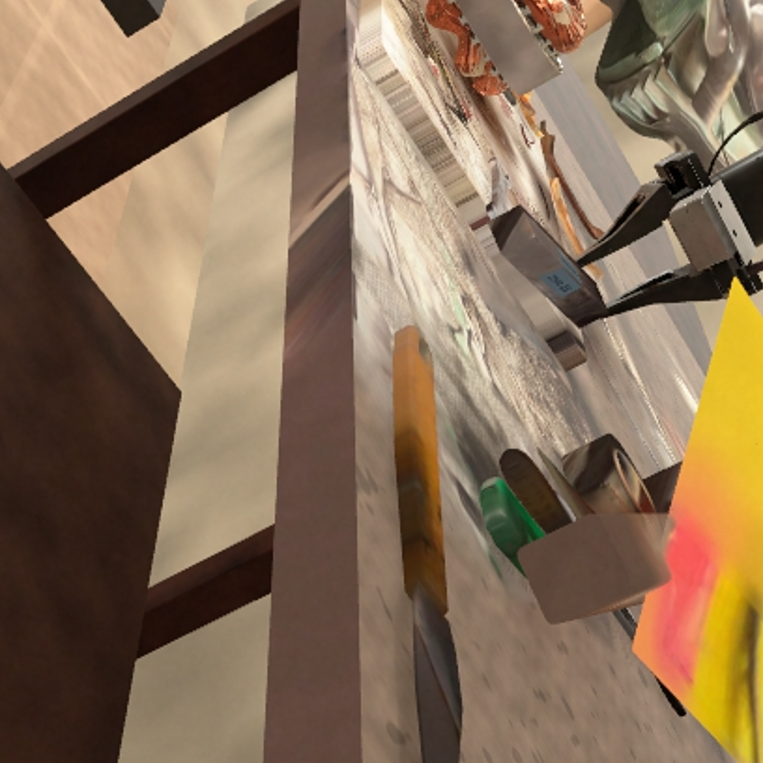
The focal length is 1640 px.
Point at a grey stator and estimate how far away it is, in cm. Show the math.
Location: (537, 21)
Opposite edges: (432, 25), (586, 25)
Size in pixels = 586 − 432 = 154 px
Actual size ≈ 9.4 cm
Distance from the camera = focal length × actual size / size in pixels = 1640 × 9.4 / 154 = 100.1 cm
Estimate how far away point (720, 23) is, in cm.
132.6
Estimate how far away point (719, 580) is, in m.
0.645
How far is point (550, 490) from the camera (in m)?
0.681
